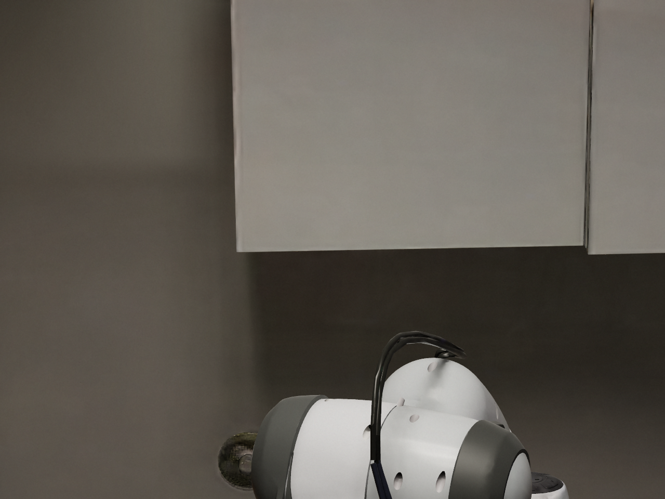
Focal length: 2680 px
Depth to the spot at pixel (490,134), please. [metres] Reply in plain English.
The spot at pixel (490,134) appears at a camera distance of 2.87 meters.
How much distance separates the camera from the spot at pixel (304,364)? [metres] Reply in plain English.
The z-distance from the camera to the spot at pixel (304,364) is 3.30 meters.
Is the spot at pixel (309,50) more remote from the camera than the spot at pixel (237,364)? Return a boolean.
false
